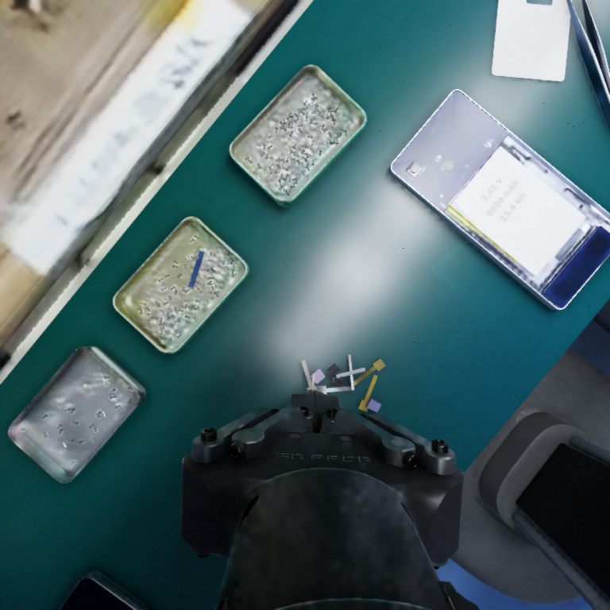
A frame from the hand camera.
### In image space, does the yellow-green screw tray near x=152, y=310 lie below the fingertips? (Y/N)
N.

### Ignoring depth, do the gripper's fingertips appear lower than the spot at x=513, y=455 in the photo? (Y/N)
N.

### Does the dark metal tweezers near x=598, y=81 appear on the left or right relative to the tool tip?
Right.

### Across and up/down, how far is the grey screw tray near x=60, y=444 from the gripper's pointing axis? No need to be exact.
Move 19 centimetres left and 5 centimetres down.

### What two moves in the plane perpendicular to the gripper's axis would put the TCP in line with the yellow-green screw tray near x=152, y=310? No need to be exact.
Shift 12 centimetres left and 5 centimetres up.

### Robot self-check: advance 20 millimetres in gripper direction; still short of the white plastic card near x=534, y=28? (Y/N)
Y

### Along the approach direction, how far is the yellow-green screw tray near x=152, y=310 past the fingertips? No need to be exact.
3 centimetres forward.

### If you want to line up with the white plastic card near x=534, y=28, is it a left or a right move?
I'm going with right.

